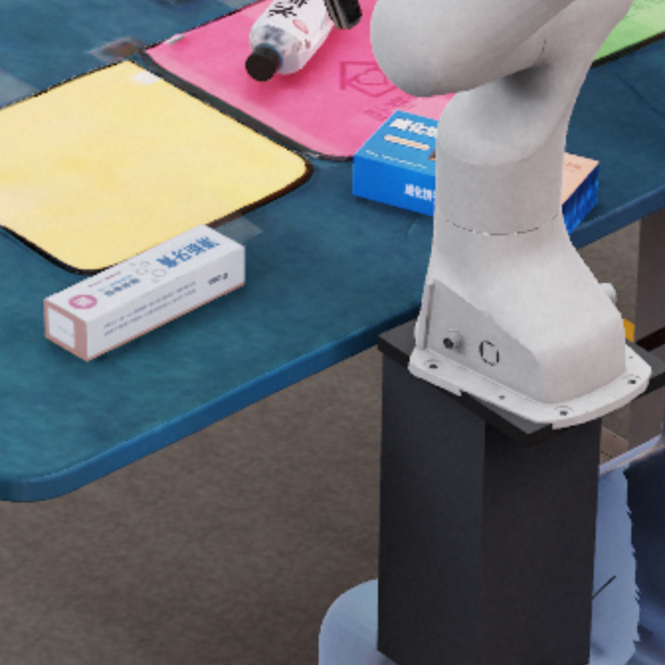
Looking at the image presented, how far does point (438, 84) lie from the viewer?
394.4 centimetres

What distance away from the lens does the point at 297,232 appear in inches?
171.67

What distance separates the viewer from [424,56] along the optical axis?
12.892ft

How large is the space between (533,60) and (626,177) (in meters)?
0.472

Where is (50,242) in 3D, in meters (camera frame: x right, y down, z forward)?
(-0.259, -0.083, 4.335)

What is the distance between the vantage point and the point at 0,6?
4723 millimetres

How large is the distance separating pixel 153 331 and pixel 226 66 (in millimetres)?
485

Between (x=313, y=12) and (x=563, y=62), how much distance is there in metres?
0.621

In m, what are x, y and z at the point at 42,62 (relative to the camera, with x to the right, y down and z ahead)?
(-0.284, -0.264, 4.628)

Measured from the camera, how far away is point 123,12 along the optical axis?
471.5 centimetres

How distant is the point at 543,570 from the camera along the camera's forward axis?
4.272 meters

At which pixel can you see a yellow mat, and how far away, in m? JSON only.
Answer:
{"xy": [153, 147], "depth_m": 4.484}

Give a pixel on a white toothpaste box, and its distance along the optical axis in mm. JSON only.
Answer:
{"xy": [101, 327], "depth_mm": 4164}

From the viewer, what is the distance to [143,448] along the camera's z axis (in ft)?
13.397

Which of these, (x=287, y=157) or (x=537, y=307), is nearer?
(x=537, y=307)

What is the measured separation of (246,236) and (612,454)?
108.1cm

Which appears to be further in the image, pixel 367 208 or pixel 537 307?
pixel 367 208

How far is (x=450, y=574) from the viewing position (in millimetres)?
4253
